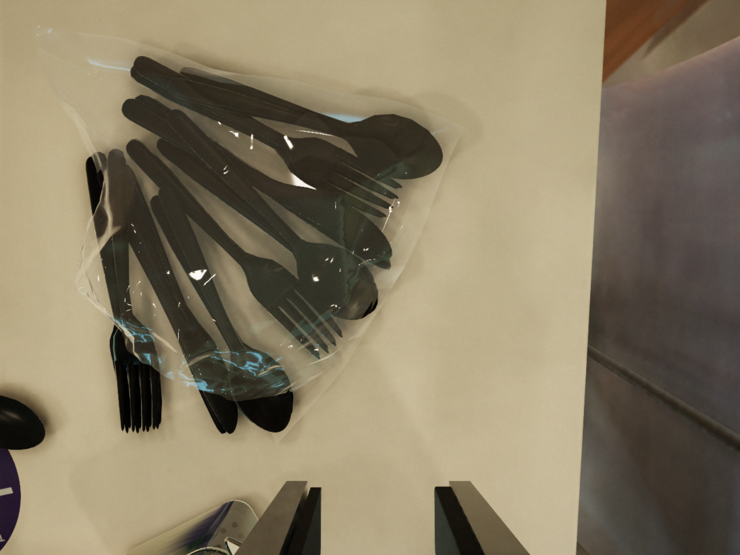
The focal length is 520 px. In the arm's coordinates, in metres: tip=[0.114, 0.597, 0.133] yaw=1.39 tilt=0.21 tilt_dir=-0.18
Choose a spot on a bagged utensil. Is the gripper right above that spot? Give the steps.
Bagged utensil: at (95, 184)
Going straight down, the gripper lands at: (372, 318)
Gap right in the image ~ -0.148 m
Gap up in the image ~ 0.072 m
Image right, in the arm's axes = (cos(yaw), sin(yaw)) = (cos(1.39), sin(1.39)) = (0.180, 0.984)
Image up, in the arm's axes = (-sin(yaw), cos(yaw)) = (-0.984, 0.180)
Move = gap right * image right + gap up * image up = -0.148 * (0.180, 0.984) + 0.072 * (-0.984, 0.180) = (-0.097, -0.133) m
Target = tip + move = (0.114, 0.597) + (-0.097, -0.133) = (0.017, 0.464) m
Length of the move = sqrt((-0.097)**2 + (-0.133)**2) = 0.165 m
Lined up (within 0.02 m)? 0.165 >= 0.02, so no
